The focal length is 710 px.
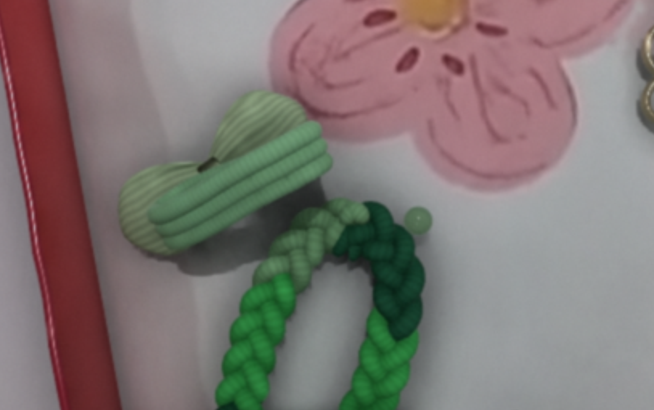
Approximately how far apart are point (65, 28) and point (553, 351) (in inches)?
5.44

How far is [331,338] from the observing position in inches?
6.54

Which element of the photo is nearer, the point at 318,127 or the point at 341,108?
the point at 318,127

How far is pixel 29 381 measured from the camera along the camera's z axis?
16.9 cm

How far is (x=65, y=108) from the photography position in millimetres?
173

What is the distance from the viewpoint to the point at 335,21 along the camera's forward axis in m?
0.17

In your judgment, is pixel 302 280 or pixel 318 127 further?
pixel 302 280

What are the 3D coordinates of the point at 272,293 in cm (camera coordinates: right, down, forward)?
(-1.2, 2.0, 16.0)

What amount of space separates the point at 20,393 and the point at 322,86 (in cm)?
10.0

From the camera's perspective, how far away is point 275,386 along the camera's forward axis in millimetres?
166

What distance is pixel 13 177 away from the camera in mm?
174

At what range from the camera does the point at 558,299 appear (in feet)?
0.52

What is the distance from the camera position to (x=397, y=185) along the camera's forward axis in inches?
6.53

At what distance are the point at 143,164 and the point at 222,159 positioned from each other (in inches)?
0.89

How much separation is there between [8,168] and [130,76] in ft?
0.12

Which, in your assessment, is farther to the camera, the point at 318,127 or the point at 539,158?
the point at 539,158

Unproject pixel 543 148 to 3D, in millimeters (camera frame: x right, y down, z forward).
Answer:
(50, -13, 161)

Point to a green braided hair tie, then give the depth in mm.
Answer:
(246, 373), 157 mm
